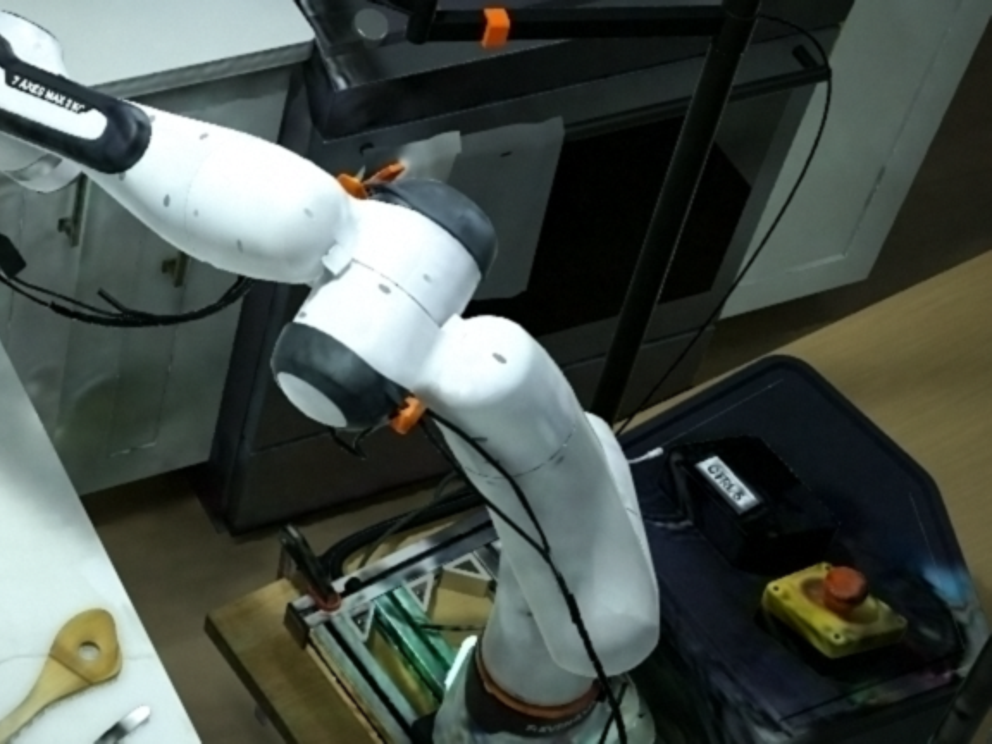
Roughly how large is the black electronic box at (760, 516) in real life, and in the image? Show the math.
True size ≈ 15.9 cm
Edge pixels: (691, 442), (803, 563)
Size in pixels = √((803 − 691)² + (563 − 442)²) = 165 px
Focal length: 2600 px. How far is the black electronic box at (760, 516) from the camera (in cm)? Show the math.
Distance = focal length × true size / size in pixels = 2600 × 15.9 / 165 = 250.5 cm
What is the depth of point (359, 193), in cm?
210.7
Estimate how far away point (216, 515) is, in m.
3.617
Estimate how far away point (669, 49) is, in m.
3.201
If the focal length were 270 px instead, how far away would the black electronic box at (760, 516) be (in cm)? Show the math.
Distance = focal length × true size / size in pixels = 270 × 15.9 / 165 = 26.0 cm
